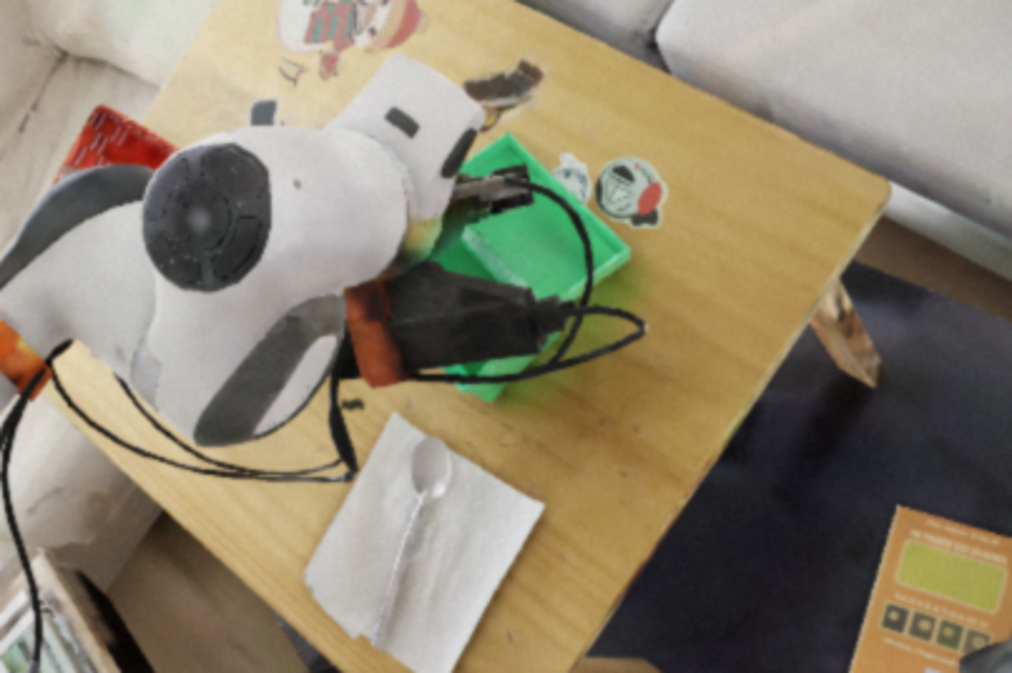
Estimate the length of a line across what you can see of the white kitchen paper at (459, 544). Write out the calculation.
Physical size: about 15.0 cm
Edges: (396, 657), (497, 479)
Size in the image = sqrt((497 - 396)^2 + (657 - 479)^2) = 205 px
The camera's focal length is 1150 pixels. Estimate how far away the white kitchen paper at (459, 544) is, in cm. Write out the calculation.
Distance = focal length * physical size / size in the image = 1150 * 15.0 / 205 = 84.1 cm
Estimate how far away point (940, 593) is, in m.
1.176
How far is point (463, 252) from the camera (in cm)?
89.3
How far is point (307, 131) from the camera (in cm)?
58.1
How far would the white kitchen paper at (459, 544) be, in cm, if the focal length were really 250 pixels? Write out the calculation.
Distance = focal length * physical size / size in the image = 250 * 15.0 / 205 = 18.3 cm
